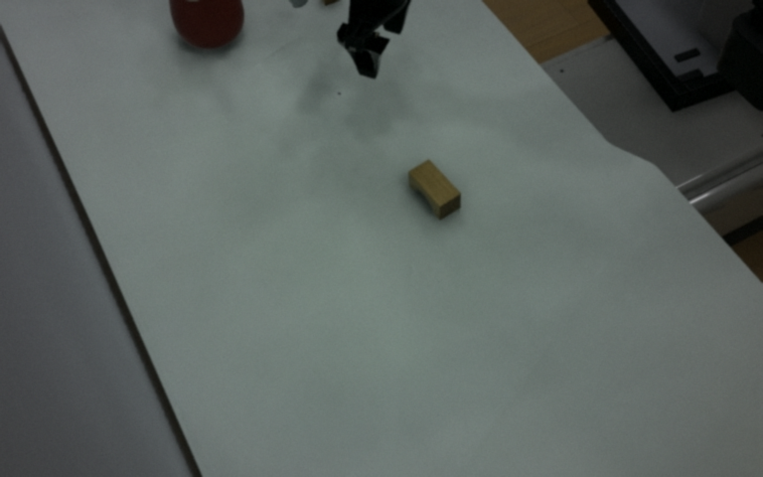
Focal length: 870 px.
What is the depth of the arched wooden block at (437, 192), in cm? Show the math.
True size ≈ 6.4 cm
Edges: (415, 167), (454, 211)
Size in pixels = sqrt((454 - 415)^2 + (211 - 167)^2) = 59 px
Distance = focal length * true size / size in pixels = 870 * 6.4 / 59 = 94.4 cm
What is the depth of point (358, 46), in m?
0.900
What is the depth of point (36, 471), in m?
0.289
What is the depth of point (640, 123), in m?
1.485
